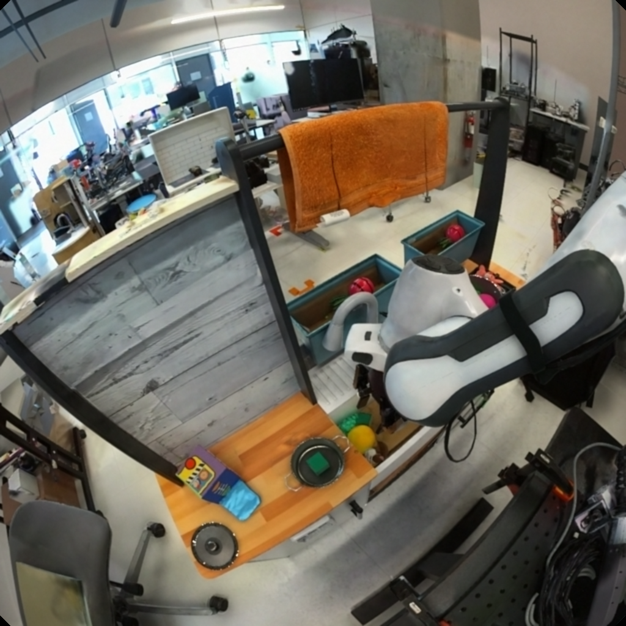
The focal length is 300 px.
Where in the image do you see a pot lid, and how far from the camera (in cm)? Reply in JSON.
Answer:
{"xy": [209, 540], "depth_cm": 42.5}

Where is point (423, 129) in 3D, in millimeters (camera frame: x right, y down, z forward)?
(180, -299, 404)

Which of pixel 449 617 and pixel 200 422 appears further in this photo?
pixel 200 422

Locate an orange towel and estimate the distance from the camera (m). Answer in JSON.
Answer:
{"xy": [404, 139], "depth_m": 0.394}

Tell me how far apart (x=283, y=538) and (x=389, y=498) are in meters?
0.65

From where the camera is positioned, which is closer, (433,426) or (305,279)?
(433,426)

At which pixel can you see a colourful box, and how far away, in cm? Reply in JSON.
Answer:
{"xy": [203, 466], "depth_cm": 46.5}

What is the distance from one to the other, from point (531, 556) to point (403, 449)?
32.9 centimetres

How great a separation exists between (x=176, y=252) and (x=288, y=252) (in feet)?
5.75

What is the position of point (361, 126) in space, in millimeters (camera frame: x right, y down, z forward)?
(65, -251, 346)

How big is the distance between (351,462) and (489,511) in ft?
2.41

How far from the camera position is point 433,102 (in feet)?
1.29

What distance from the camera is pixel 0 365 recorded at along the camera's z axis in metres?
1.04

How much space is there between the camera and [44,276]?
0.24m

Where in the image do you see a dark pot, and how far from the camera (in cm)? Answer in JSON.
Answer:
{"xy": [300, 469], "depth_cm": 52.0}

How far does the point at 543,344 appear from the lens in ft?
0.56

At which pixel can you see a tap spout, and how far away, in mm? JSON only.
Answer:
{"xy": [336, 330], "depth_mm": 524}

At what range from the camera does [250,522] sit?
0.45m

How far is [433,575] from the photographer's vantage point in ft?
1.71

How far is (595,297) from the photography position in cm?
13.6

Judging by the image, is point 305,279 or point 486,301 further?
point 305,279

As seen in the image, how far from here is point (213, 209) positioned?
319 millimetres
